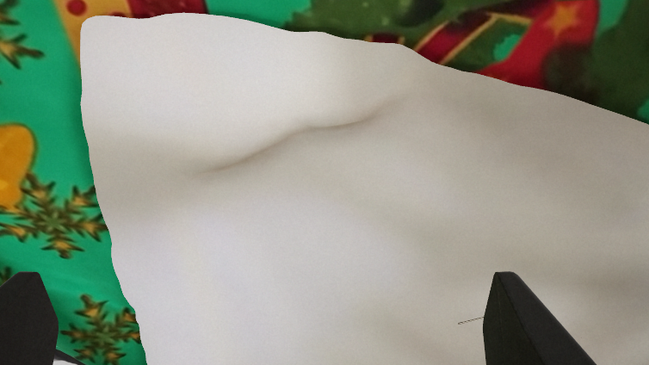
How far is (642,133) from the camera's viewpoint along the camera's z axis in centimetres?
24.8

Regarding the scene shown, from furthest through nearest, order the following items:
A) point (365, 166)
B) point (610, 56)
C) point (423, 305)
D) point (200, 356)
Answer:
point (200, 356) → point (423, 305) → point (365, 166) → point (610, 56)

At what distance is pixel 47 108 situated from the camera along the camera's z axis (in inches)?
9.75

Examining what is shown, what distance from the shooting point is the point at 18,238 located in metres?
0.288

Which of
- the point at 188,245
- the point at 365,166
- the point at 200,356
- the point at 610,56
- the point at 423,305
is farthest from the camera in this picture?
the point at 200,356

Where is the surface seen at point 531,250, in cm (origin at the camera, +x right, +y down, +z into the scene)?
(8.2, 2.7, 28.3)

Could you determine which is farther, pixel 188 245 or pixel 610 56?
pixel 188 245

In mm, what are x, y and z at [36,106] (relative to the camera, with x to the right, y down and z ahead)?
(-99, -26, 247)

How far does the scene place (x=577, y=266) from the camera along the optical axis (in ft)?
0.936

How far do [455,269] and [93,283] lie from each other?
6.12 inches

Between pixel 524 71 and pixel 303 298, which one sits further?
pixel 303 298

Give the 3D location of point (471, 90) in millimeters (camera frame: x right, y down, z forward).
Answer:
(49, -31, 239)

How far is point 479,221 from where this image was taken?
27.5 centimetres

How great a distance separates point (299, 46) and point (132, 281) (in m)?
0.136

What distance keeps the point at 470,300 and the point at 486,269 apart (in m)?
0.022

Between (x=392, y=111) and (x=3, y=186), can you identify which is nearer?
(x=392, y=111)

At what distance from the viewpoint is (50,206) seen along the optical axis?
27.7cm

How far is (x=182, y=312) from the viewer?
316 millimetres

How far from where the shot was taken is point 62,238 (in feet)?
0.944

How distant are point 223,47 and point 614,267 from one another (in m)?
0.176

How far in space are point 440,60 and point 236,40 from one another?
68 mm

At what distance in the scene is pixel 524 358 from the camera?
0.307 ft
